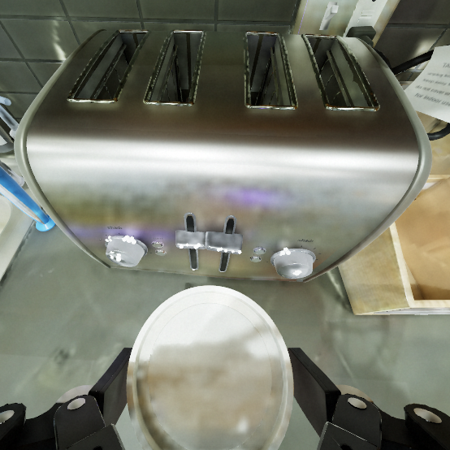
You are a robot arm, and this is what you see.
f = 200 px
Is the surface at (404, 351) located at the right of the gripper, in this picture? yes
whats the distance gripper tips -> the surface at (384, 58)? Looks like 33.7 cm.
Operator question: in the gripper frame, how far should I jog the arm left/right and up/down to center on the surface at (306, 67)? The gripper should go 7.9 cm to the right and 21.2 cm up.
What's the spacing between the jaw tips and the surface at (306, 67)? About 22.7 cm.
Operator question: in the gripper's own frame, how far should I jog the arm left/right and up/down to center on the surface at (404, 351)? The sideways and vertical offset from the gripper's axis to the surface at (404, 351) is 24.3 cm to the right and 6.6 cm down.
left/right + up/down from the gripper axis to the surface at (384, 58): To line the gripper up with the surface at (384, 58) in its own frame, it should move 19.0 cm to the right and 26.9 cm up.
